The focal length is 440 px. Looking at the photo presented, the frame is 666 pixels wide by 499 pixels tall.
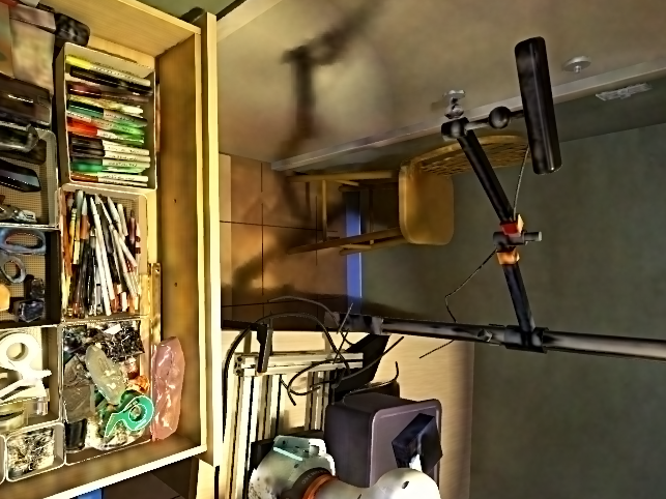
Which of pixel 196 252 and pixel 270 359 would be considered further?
pixel 270 359

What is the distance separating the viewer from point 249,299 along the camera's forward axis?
6.285 ft

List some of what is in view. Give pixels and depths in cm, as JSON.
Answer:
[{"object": "blue scissors", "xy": [3, 234], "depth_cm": 64.4}, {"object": "wooden chair", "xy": [429, 213], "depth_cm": 181.2}]

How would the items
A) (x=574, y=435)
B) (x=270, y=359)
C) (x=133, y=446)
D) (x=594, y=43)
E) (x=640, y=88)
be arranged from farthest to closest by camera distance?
(x=574, y=435) > (x=640, y=88) > (x=594, y=43) > (x=270, y=359) > (x=133, y=446)

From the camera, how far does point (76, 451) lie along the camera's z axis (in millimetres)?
676

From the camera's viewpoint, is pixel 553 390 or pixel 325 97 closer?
pixel 325 97

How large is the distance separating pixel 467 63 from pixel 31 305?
1062mm

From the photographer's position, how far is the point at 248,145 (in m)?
1.757

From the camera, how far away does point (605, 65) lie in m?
1.145

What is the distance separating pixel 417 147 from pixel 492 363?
970 millimetres

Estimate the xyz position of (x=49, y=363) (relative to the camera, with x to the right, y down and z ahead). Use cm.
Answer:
(-47.1, 19.0, 69.4)

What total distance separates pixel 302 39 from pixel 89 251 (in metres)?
0.624

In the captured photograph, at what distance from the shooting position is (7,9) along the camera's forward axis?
61.6 cm

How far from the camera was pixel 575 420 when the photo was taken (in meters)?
1.696

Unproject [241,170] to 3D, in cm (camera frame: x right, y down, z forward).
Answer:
(-40.2, -34.6, 191.9)

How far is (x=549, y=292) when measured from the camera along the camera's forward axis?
177.2 centimetres

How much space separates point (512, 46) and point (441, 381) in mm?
1059

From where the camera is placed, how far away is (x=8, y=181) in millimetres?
639
